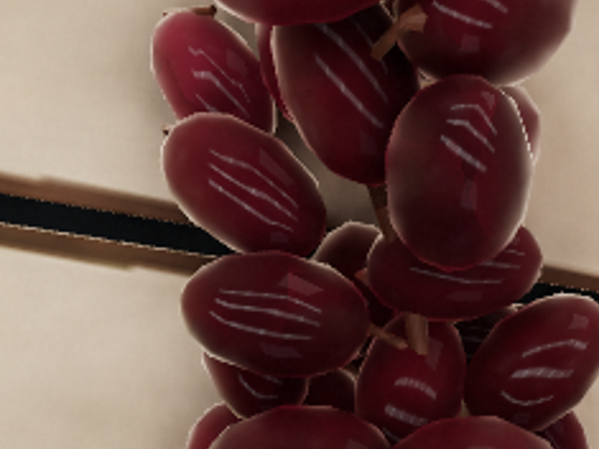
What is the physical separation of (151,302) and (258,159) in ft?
0.15

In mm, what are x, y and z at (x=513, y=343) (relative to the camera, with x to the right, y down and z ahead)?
(32, 18, 85)

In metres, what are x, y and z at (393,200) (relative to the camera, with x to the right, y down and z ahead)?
(0.011, -0.003, 0.070)

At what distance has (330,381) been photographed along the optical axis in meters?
0.11

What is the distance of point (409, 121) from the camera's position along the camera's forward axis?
0.214 feet

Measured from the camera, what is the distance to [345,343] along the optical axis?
0.08 meters

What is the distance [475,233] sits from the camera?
67 mm

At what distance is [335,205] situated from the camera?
4.78 inches

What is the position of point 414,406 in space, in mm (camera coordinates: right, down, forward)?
(17, 27, 85)

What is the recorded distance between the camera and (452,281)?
84 mm

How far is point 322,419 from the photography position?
7.6 cm

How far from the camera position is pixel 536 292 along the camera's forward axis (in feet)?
0.41

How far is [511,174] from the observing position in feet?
0.21

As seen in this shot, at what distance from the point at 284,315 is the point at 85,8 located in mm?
75
